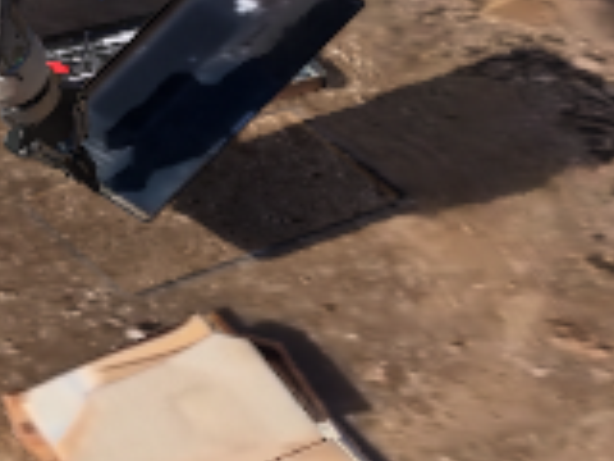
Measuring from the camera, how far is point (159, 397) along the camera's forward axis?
314.2 centimetres

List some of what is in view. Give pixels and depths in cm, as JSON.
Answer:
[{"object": "dark laptop cover", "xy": [159, 109], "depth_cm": 337.3}, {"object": "cardboard sheet", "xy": [40, 436], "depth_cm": 310.4}]

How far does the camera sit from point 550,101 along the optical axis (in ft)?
11.88

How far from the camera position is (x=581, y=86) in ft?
11.96

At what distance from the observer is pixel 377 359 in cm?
321.2

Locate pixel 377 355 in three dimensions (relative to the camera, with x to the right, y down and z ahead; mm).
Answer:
(66, 117, 3218)

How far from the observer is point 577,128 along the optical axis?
3572 mm

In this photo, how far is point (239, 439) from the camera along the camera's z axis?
308.5cm

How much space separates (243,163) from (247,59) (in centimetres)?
18.5

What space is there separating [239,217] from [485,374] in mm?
367

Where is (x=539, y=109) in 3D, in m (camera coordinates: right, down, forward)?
(0.242, -0.126, 3.607)

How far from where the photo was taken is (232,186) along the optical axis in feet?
11.43

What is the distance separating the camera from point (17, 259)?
3369 mm
